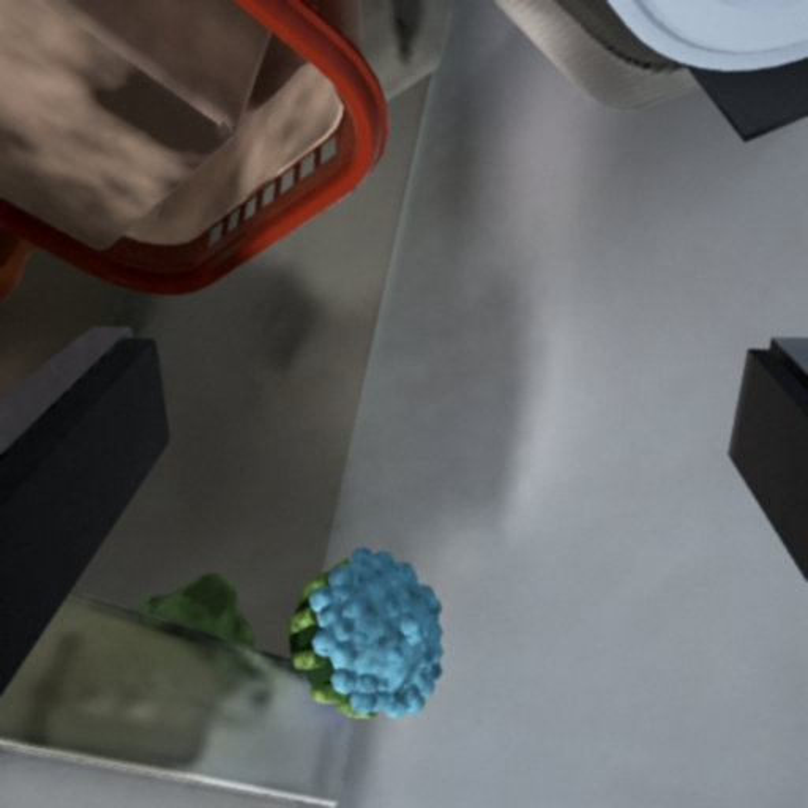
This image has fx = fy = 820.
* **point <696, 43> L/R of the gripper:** Right.
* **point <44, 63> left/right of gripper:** Left.
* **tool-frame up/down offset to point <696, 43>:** 1.2 inches up.
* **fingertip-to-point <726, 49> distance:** 6.3 inches.
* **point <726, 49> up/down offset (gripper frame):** 1.1 inches up.
